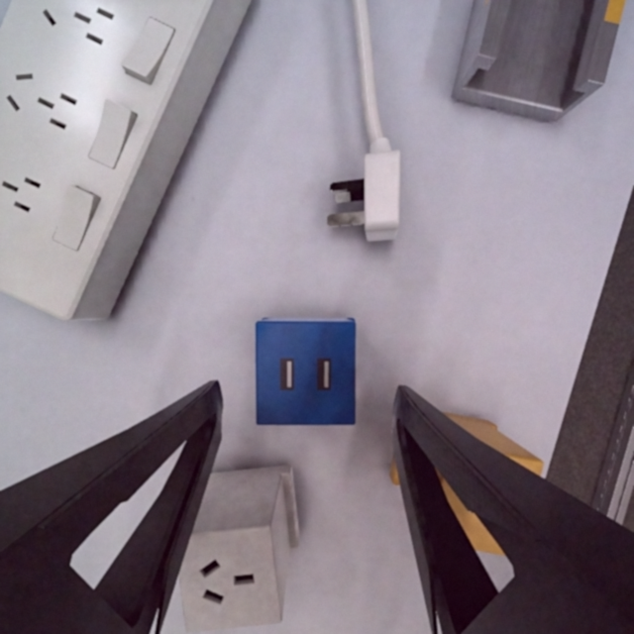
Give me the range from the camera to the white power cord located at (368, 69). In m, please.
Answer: 0.124 metres
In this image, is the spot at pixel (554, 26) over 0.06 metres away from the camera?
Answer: yes
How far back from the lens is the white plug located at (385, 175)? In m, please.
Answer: 0.113 metres
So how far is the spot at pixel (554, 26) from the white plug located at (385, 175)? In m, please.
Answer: 0.141 metres
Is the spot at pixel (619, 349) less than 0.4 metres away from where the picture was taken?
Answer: no
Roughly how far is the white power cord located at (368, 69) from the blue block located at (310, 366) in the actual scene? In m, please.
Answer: 0.147 metres
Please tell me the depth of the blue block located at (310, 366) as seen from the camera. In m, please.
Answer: 0.108 metres
